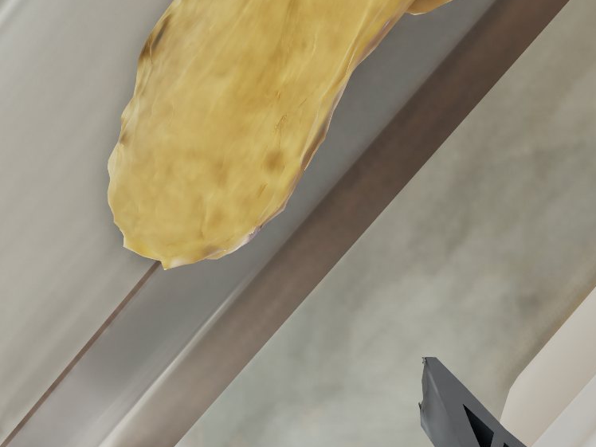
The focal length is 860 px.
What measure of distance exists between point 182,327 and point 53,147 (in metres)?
0.146

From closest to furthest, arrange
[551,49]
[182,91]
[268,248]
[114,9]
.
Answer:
[182,91] → [114,9] → [268,248] → [551,49]

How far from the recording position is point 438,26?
31.7 cm

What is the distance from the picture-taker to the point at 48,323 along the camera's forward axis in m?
0.221

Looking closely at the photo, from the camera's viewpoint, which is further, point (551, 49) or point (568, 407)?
point (551, 49)

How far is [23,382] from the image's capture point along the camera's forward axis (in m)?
0.223

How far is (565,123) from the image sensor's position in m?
0.430

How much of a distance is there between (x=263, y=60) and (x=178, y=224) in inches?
1.55

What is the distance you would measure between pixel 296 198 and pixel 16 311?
14.8 cm

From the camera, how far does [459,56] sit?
42.7 cm

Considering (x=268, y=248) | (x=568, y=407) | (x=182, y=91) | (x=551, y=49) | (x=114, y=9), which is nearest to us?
(x=568, y=407)

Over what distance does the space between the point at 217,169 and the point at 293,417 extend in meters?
0.303

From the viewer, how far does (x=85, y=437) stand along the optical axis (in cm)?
35.4

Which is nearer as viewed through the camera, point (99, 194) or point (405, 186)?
point (99, 194)

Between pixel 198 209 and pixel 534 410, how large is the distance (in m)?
0.181

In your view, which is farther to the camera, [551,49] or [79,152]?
[551,49]

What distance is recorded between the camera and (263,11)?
0.176 meters

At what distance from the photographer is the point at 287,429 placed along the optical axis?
18.22 inches

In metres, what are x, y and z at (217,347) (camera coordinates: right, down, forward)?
(-0.043, 0.065, 0.461)

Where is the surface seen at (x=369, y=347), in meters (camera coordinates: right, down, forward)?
(0.036, 0.064, 0.453)

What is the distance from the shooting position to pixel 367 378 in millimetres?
454

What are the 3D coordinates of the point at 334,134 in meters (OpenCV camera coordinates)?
(0.013, -0.031, 0.300)

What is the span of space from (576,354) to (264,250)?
13.6cm
